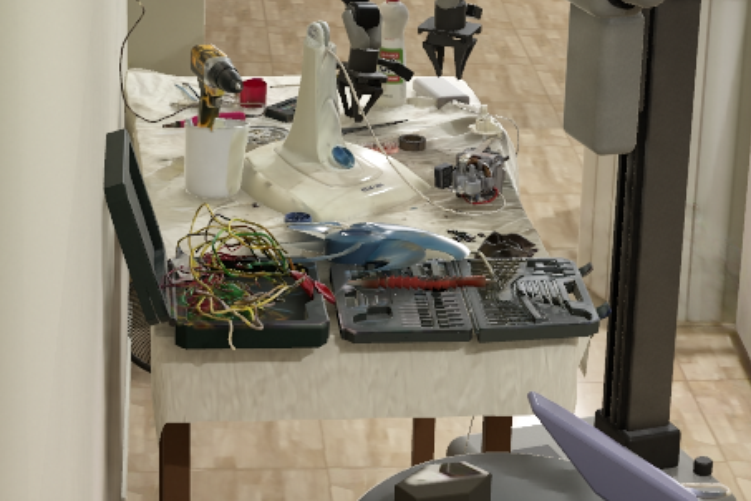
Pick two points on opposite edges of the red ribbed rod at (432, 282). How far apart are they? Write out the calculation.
Real size ≈ 24.0 cm
Edge pixels: (348, 282), (496, 282)
Apparent size = 496 − 348 = 148 px
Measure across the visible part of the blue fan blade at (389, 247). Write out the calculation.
Real size ≈ 29.8 cm
Edge pixels: (287, 247), (465, 247)
Apparent size = 465 − 287 = 178 px
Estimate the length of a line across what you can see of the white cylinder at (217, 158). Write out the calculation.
Real size ≈ 10.5 cm
Edge pixels: (184, 158), (243, 158)
Apparent size = 243 − 184 = 59 px
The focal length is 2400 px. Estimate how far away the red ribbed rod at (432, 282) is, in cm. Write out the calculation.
Distance from the camera = focal length × real size / apparent size = 2400 × 24.0 / 148 = 389.2 cm
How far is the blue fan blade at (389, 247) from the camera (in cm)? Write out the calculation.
Distance from the camera = focal length × real size / apparent size = 2400 × 29.8 / 178 = 401.8 cm
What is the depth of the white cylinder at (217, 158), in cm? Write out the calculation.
Distance from the camera = focal length × real size / apparent size = 2400 × 10.5 / 59 = 427.1 cm
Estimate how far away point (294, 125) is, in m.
4.358
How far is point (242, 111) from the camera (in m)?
4.781
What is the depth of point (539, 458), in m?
3.777
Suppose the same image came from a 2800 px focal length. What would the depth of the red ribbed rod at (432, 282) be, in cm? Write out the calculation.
Distance from the camera = focal length × real size / apparent size = 2800 × 24.0 / 148 = 454.1 cm
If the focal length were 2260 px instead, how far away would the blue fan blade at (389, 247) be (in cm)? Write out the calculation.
Distance from the camera = focal length × real size / apparent size = 2260 × 29.8 / 178 = 378.4 cm
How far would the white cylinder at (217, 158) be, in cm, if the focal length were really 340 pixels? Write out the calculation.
Distance from the camera = focal length × real size / apparent size = 340 × 10.5 / 59 = 60.5 cm
